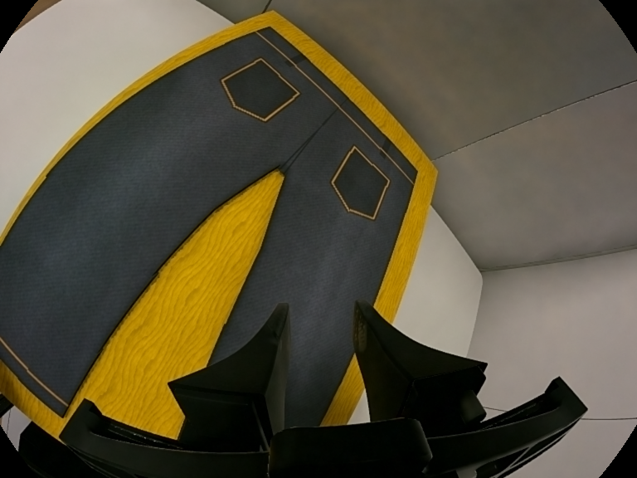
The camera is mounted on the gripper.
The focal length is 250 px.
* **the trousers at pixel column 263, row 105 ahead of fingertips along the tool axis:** 14 cm
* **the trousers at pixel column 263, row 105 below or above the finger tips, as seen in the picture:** above
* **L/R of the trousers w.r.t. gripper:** left
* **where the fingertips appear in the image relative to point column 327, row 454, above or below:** above
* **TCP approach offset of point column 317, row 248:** 11 cm
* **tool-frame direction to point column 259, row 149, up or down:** up
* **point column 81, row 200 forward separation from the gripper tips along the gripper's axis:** 3 cm
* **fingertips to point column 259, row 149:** 15 cm
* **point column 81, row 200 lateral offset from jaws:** left 17 cm
